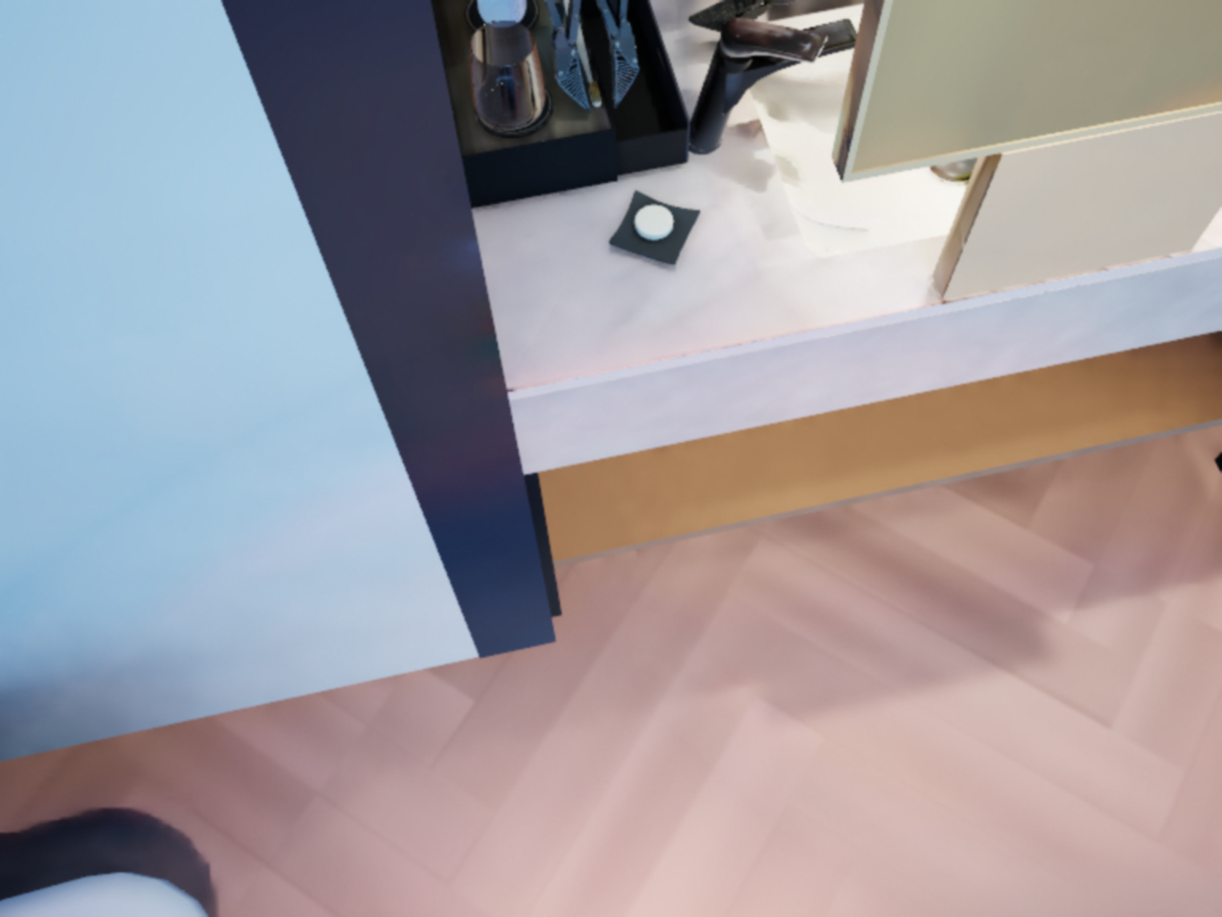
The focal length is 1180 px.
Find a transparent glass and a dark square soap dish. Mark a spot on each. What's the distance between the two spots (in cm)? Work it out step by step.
Transparent glass: at (508, 83), depth: about 123.5 cm
Dark square soap dish: at (654, 250), depth: about 131.6 cm
Gap in the image plane: about 22.5 cm
Depth gap = 131.6 - 123.5 = 8.1 cm
Total distance = sqrt(gap in the image plane^2 + depth gap^2) = sqrt(22.5^2 + 8.1^2) = 23.9 cm
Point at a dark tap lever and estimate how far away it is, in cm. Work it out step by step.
Pixel: (737, 34)
Opposite edges: (721, 35), (825, 44)
Apparent span = sqrt((825 - 721)^2 + (44 - 35)^2) = 104 px
Physical span: about 11.2 cm
Depth = focal length * physical span / apparent span = 1180 * 11.2 / 104 = 127.1 cm
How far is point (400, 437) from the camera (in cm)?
124.9
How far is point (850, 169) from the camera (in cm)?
105.0
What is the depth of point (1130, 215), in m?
1.218
